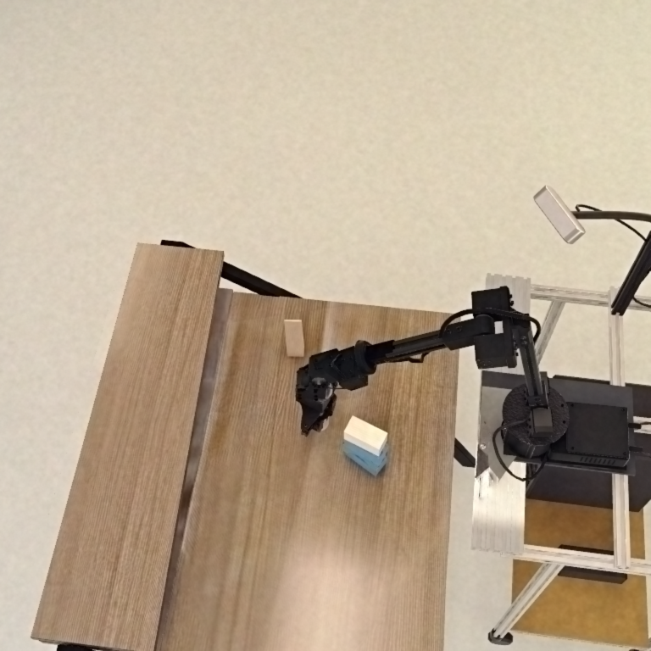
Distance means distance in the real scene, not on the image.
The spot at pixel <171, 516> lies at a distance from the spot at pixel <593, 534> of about 105 centimeters.
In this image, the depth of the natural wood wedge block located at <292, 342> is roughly 151 centimeters.
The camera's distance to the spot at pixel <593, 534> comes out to 193 centimeters.
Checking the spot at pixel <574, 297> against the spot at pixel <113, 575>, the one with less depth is the spot at pixel <113, 575>.
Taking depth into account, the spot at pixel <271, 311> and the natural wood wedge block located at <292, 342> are 10 centimeters apart.
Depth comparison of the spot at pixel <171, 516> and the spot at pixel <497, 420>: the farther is the spot at pixel <497, 420>.
